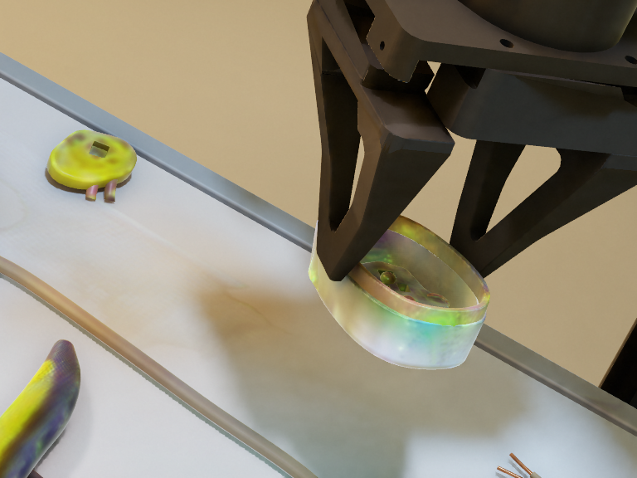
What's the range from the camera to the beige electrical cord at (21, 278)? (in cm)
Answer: 61.2 centimeters.
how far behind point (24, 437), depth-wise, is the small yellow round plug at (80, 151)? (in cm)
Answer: 13.2 centimeters.
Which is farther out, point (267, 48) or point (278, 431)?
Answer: Point (267, 48).
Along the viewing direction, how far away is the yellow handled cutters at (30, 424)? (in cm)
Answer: 54.6 centimeters.
